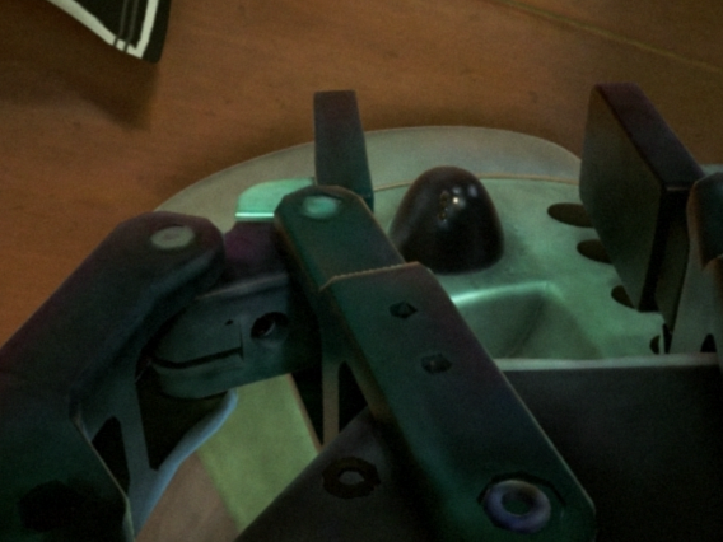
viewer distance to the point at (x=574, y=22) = 269 millimetres.
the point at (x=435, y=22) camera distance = 256 millimetres.
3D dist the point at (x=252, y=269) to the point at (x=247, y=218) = 14 millimetres.
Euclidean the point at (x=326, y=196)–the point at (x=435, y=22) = 141 millimetres.
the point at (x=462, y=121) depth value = 276 millimetres.
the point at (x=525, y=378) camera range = 100 millimetres.
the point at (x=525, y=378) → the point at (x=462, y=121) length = 184 millimetres.
